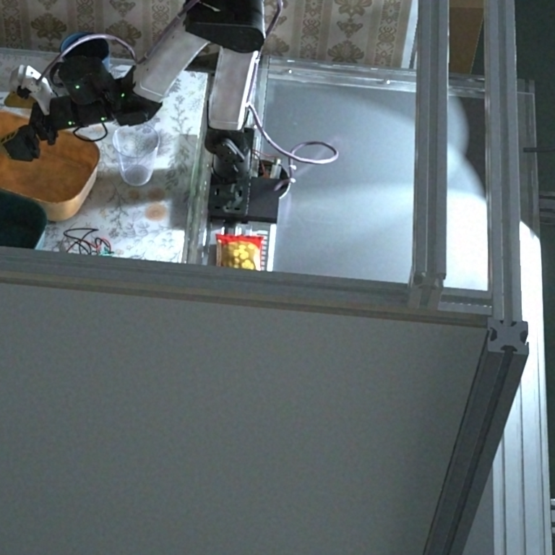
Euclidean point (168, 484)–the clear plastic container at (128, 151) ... 3.6 ft
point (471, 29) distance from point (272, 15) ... 1.6 ft
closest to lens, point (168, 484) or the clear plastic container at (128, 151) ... point (168, 484)
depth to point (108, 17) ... 9.7 ft
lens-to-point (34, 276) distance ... 5.0 ft
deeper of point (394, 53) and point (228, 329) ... point (394, 53)
